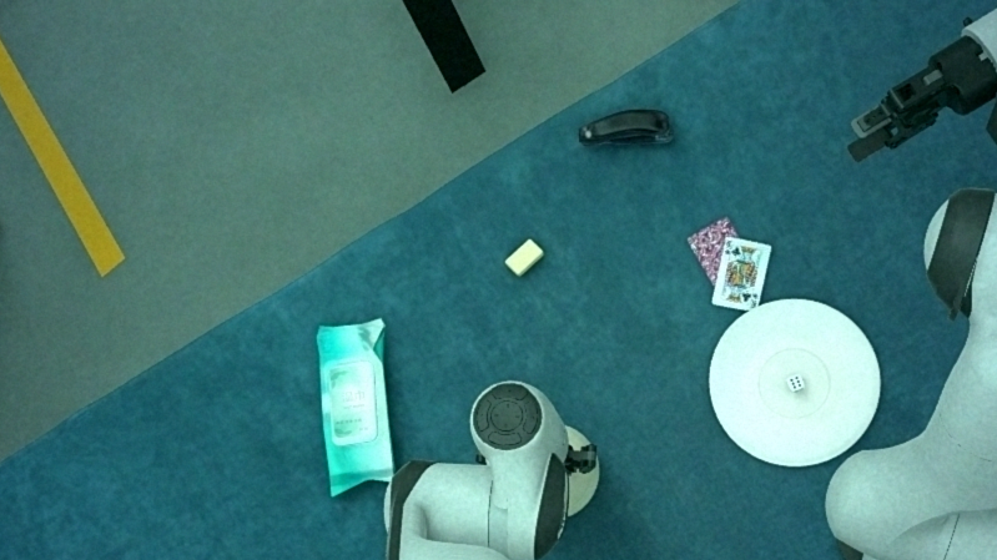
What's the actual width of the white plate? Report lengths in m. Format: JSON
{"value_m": 0.20}

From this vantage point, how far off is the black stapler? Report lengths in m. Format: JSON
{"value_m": 2.30}

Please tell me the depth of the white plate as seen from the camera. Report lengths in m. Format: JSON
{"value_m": 2.27}

